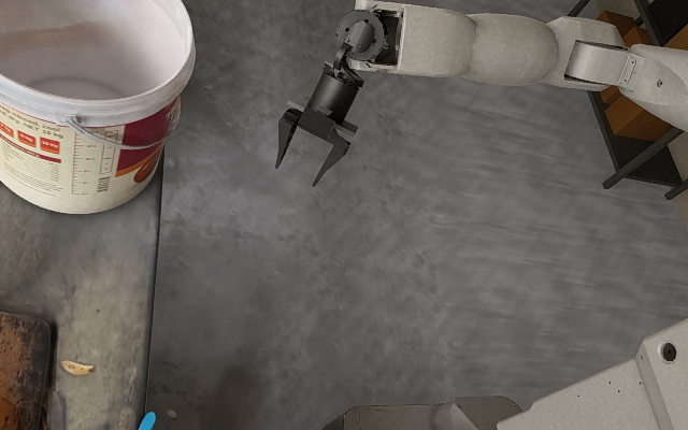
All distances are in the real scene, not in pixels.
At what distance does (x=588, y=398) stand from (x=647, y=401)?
120 millimetres

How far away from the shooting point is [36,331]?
0.889 metres

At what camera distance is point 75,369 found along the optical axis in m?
0.898

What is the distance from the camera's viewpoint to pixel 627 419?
979mm

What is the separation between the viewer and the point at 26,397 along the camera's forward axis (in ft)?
2.757

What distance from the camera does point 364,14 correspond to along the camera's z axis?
0.832 m

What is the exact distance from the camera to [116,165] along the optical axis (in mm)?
933

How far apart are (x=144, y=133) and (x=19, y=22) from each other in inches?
11.40

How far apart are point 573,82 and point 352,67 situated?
39.0cm

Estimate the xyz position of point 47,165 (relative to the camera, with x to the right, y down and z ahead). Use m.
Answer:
(-0.416, -0.070, 0.895)

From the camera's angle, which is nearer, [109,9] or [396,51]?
[396,51]

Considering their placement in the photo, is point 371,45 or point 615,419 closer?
point 371,45

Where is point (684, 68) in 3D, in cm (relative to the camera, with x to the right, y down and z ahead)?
(49.4, -21.3, 92.5)

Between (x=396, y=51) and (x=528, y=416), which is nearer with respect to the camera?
(x=396, y=51)

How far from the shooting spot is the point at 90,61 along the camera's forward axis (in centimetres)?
110.5

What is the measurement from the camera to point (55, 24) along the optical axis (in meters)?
1.022

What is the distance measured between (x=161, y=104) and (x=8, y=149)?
0.234 meters
